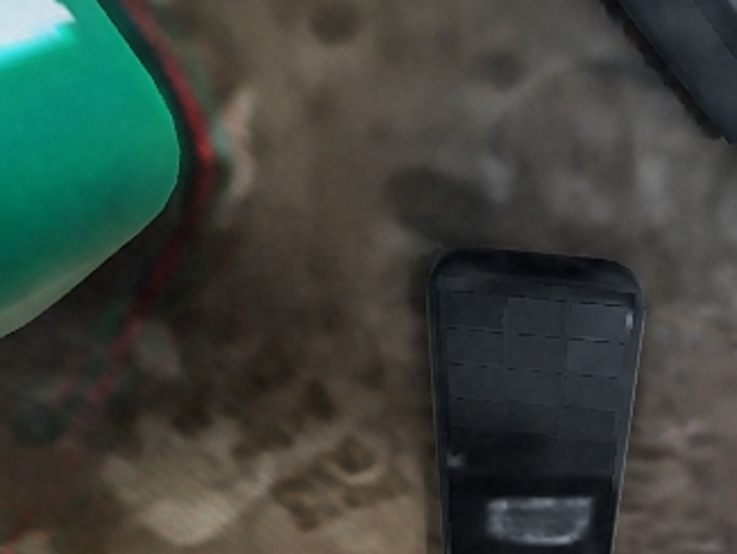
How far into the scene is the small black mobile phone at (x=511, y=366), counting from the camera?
Roughly 163 mm.

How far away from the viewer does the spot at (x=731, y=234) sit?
Roughly 152 mm.

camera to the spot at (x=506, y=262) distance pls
Roughly 156 mm.

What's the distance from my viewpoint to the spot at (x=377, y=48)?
Roughly 153 mm.

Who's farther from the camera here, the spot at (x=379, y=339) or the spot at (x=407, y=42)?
The spot at (x=379, y=339).

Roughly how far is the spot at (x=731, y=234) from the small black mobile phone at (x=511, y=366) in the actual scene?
Roughly 57 mm.

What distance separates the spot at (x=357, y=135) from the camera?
Roughly 160 mm.

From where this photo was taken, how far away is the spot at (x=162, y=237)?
Roughly 179 mm.

